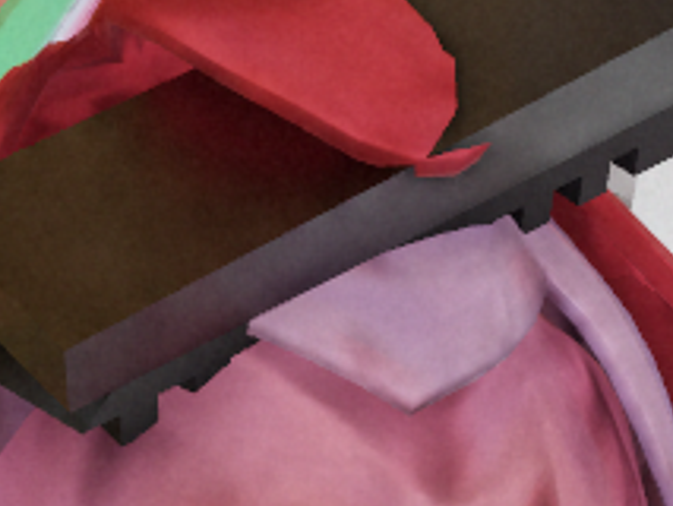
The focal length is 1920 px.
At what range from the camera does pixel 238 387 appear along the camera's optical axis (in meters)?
0.085

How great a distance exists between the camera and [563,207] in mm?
116

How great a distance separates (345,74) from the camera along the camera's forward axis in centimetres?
8.8

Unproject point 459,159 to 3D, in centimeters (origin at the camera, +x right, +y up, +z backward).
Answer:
(0.6, 0.4, -8.8)

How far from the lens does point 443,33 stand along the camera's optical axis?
9.5cm

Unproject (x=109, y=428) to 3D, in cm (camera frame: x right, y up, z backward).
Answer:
(-1.0, -0.8, -8.4)

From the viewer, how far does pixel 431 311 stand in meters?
0.088

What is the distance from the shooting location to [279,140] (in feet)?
0.290

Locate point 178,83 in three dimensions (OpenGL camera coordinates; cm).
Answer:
(-0.8, 0.8, -9.2)

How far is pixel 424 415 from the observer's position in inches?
3.40

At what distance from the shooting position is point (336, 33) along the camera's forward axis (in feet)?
0.296

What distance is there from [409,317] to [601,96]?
1.6 cm

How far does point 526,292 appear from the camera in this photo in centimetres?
9.2
